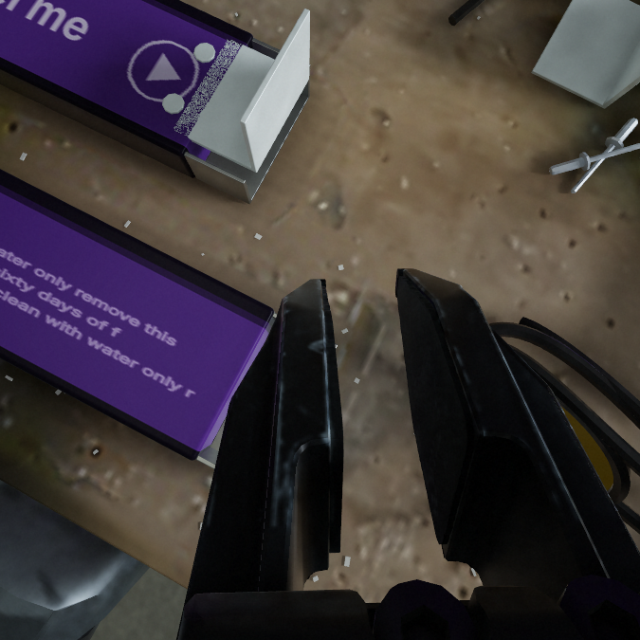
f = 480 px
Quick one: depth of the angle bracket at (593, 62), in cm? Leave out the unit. 19.4
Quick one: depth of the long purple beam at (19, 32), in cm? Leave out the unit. 17.2
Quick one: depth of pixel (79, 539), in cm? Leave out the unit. 25.9
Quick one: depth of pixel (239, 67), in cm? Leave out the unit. 17.2
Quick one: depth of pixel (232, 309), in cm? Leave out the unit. 16.2
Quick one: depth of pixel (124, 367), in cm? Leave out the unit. 15.9
